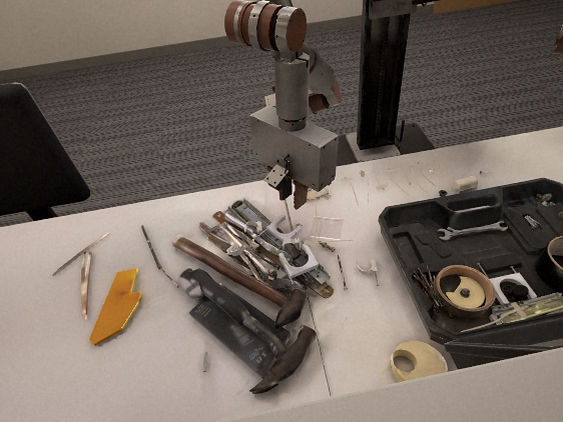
What length does the flat orange plate have? Tell me briefly. About 13.7 centimeters, I think.
What's the length of the vector from the flat orange plate near 117,303 to the white plastic pipe clip near 518,278? Answer in a sentence. The distance is about 69.6 centimeters.
